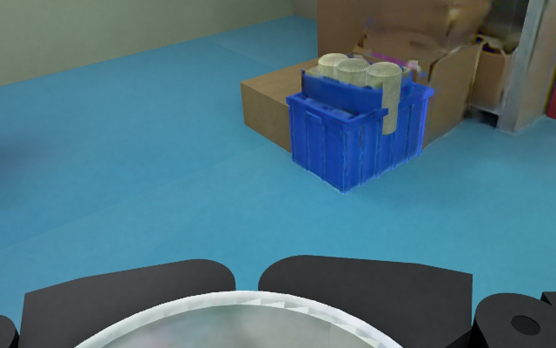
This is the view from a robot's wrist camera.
distance camera to the point at (438,293): 0.113 m.
camera depth of the point at (191,307): 0.091 m.
far object the point at (352,289) vs the point at (68,209): The point at (68,209).
the point at (420,281) depth: 0.118 m.
